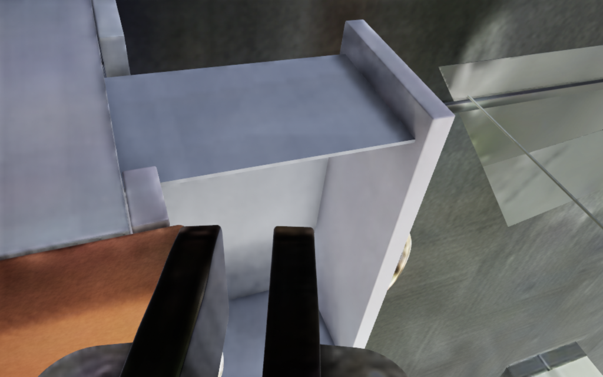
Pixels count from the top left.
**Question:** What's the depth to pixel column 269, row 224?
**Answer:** 55.3 cm

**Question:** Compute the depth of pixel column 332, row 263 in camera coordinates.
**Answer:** 55.7 cm

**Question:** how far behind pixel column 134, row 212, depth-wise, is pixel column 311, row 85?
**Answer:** 14.9 cm

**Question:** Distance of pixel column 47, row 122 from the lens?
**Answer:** 28.4 cm

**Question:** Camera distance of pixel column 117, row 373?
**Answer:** 6.0 cm

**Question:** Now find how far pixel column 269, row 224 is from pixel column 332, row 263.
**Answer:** 8.4 cm

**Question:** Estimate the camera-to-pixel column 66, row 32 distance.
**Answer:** 36.0 cm

